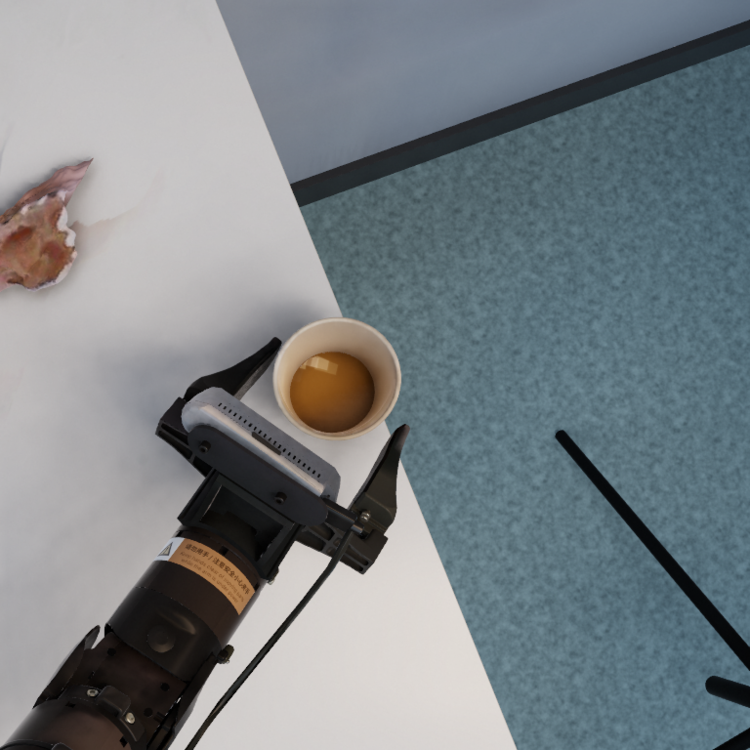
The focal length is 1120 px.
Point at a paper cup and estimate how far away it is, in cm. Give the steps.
Position in the image: (309, 381)
Edges: (272, 378), (401, 378)
Size in pixels = 401 - 272 = 129 px
Physical size ≈ 7.5 cm
Distance = focal length × physical size / size in pixels = 1120 × 7.5 / 129 = 65.1 cm
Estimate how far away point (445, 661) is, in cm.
72.2
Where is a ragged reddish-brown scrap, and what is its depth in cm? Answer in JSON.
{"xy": [45, 247], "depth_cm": 71.7}
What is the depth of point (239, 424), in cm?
55.0
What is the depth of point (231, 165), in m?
0.76
